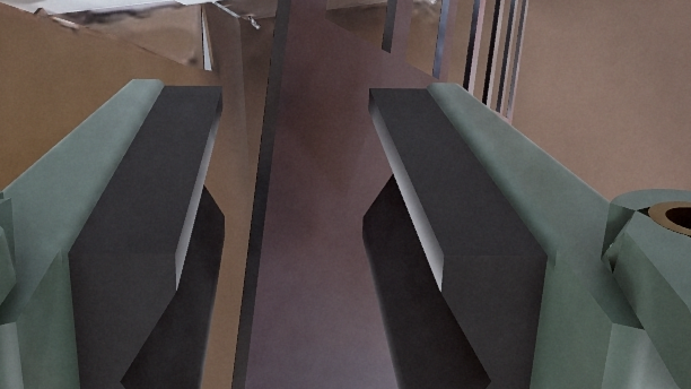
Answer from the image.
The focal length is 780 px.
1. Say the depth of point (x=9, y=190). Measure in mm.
Approx. 62 mm.
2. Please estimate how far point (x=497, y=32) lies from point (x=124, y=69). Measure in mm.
Approx. 348 mm.
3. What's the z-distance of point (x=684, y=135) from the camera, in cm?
Approx. 71.6 cm.
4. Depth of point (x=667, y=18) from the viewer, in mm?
Approx. 715 mm.
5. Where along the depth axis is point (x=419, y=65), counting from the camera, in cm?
Approx. 77.6 cm.
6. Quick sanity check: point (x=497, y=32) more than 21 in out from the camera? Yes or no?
No.
